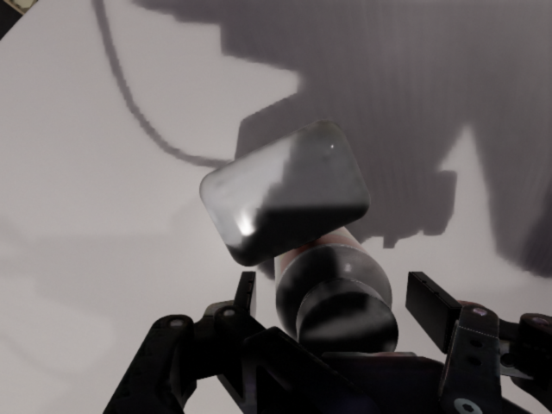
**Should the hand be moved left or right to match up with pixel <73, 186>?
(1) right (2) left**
2

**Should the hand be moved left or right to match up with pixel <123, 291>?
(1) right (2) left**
2

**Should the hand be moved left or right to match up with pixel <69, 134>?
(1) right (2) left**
2

